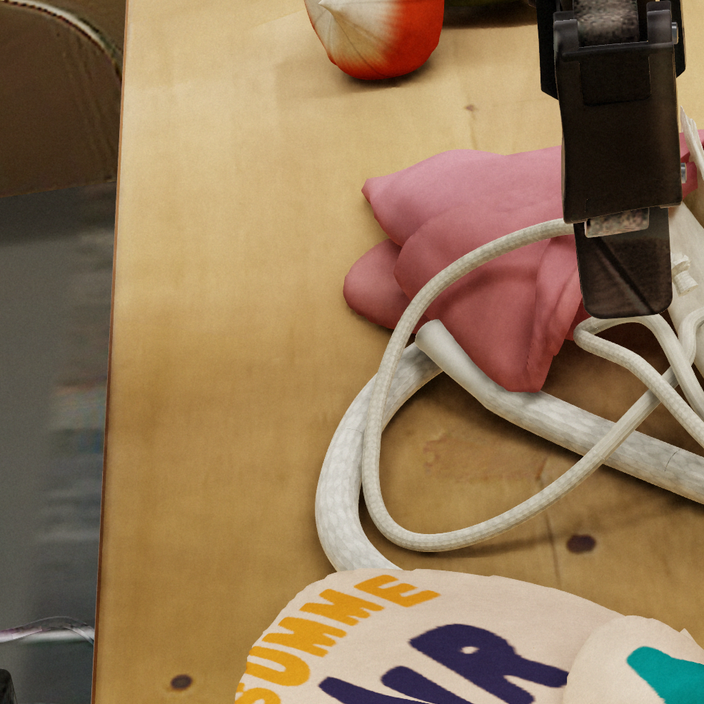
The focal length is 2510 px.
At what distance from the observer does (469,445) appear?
0.827 metres

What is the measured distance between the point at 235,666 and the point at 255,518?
0.235 feet

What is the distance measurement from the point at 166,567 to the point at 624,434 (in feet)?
0.495

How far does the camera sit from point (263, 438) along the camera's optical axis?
0.845 m

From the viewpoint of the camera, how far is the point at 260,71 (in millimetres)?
1068

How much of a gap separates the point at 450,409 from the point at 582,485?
0.064 meters

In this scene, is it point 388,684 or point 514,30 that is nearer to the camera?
point 388,684

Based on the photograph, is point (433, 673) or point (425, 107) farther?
point (425, 107)

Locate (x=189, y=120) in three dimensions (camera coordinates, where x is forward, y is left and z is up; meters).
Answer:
(1.039, 0.067, 0.096)

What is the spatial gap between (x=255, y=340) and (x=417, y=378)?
75 mm

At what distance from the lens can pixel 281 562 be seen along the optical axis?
0.789 metres

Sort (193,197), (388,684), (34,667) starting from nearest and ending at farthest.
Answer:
(388,684), (193,197), (34,667)

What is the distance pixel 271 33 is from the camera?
1.095 metres

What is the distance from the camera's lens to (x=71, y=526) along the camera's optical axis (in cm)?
226.1

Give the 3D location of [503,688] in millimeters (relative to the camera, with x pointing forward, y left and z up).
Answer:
(626, -38, -84)

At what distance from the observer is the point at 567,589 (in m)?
0.761

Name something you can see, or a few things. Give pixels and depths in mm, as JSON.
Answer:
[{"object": "thin white cord", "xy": [661, 392], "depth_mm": 759}]

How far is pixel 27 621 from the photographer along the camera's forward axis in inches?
84.91
